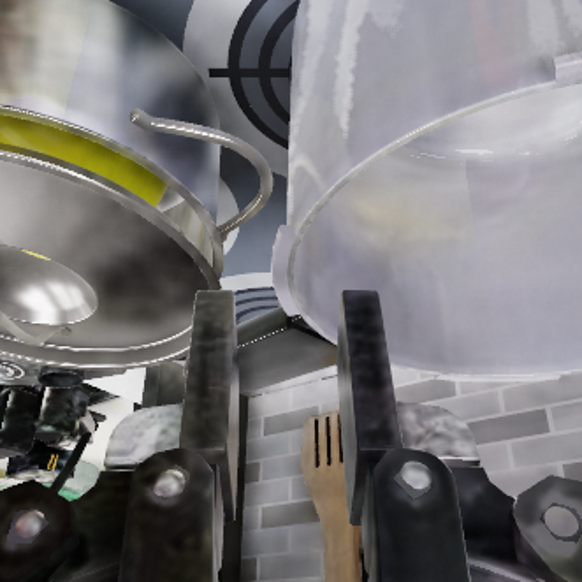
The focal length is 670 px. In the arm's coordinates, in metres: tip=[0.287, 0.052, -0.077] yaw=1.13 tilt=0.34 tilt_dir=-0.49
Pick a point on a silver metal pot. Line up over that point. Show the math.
Silver metal pot: at (43, 27)
Going straight down, the gripper lands at: (289, 261)
Offset right in the image ~ -0.063 m
Offset up in the image ~ 0.009 m
Image right, in the arm's axes = (cos(yaw), sin(yaw)) = (cos(1.13), sin(1.13)) = (0.427, 0.904)
Image up, in the arm's axes = (-sin(yaw), cos(yaw)) = (-0.904, 0.427)
Move = offset right * image right + offset up * image up = -0.063 * (0.427, 0.904) + 0.009 * (-0.904, 0.427) = (-0.035, -0.053) m
New position = tip + move = (0.287, 0.052) + (-0.035, -0.053) = (0.252, -0.001) m
Length of the move = sqrt((-0.035)**2 + (-0.053)**2) = 0.064 m
Lined up before the move (within 0.02 m)? 0.064 >= 0.02, so no
